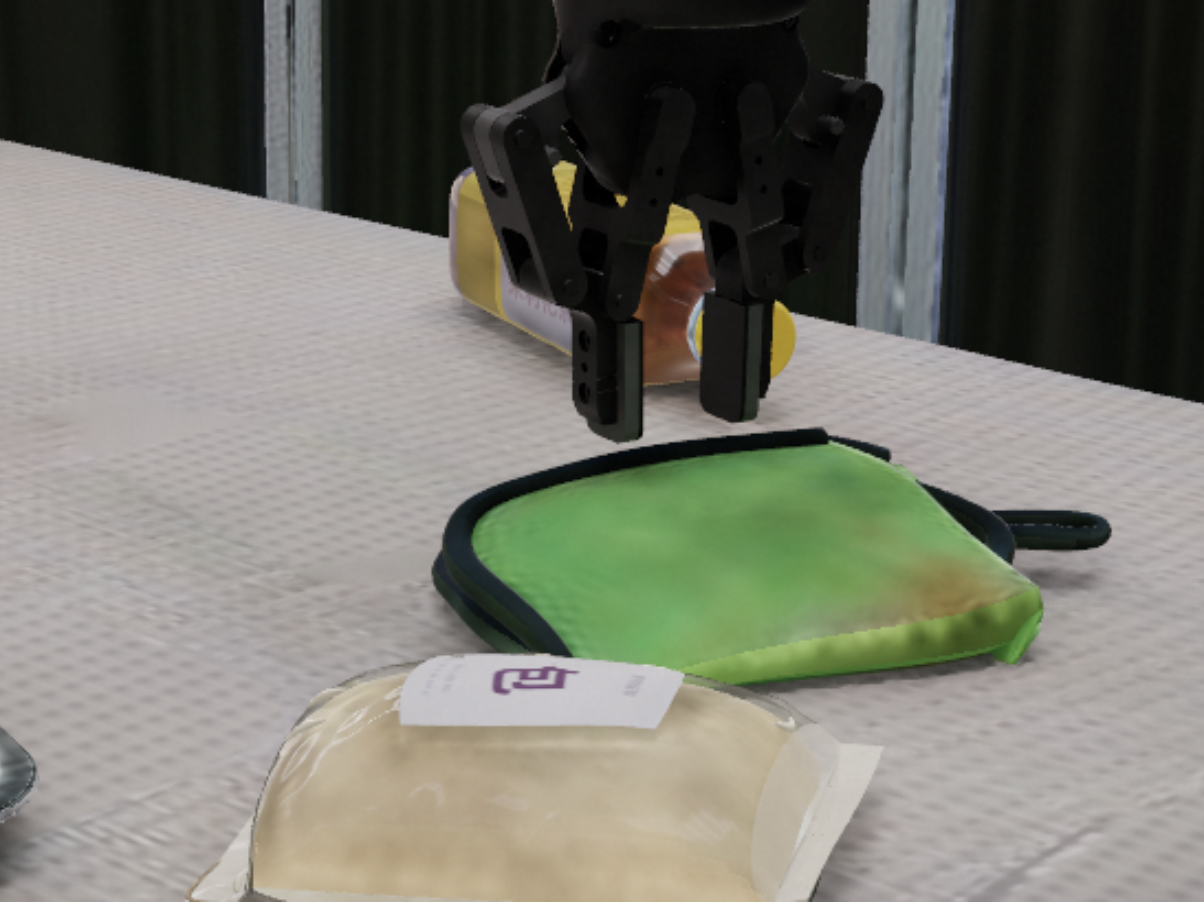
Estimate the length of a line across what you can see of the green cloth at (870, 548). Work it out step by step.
Actual size ≈ 20.3 cm
Edge pixels: (434, 584), (1111, 529)
Size in the image = √((1111 - 434)² + (584 - 529)²) = 679 px
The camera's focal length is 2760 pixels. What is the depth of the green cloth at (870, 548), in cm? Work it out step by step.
Distance from the camera = focal length × actual size / size in the image = 2760 × 20.3 / 679 = 82.5 cm
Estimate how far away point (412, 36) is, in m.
1.742
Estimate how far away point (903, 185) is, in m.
1.471
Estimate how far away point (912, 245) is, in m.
1.467
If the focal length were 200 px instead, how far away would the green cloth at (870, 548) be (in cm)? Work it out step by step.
Distance from the camera = focal length × actual size / size in the image = 200 × 20.3 / 679 = 6.0 cm
